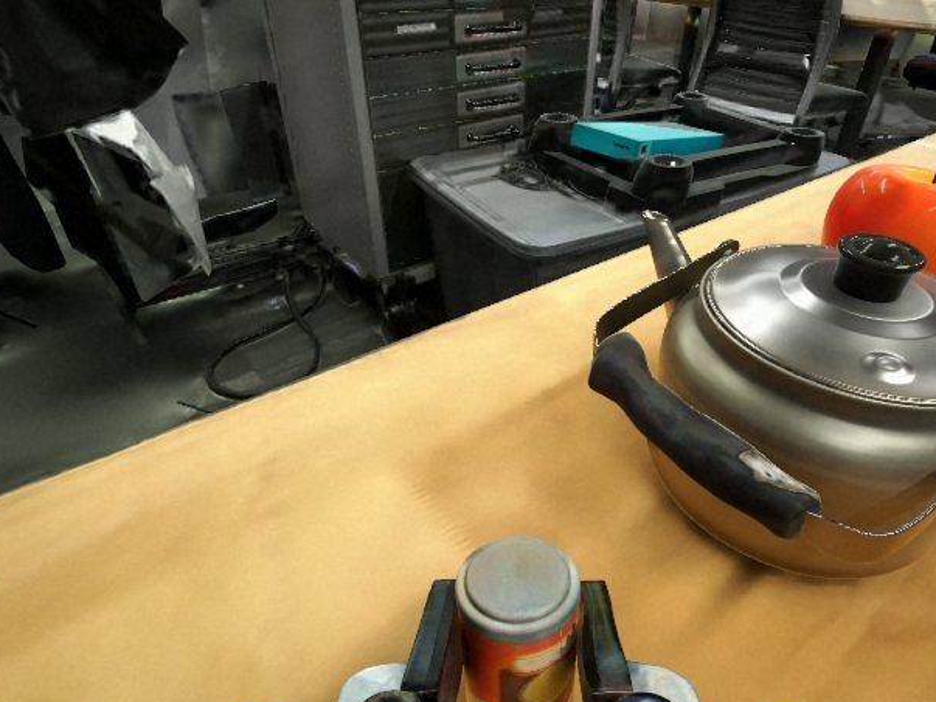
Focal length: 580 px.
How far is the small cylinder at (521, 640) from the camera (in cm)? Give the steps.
Actual size: about 2.6 cm
Edges: (461, 640), (577, 640)
Size in the image = 577 - 461 = 116 px
Distance = focal length * actual size / size in the image = 580 * 2.6 / 116 = 13.0 cm
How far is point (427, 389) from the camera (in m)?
0.267
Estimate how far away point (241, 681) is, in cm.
16.4
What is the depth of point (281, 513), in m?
0.209
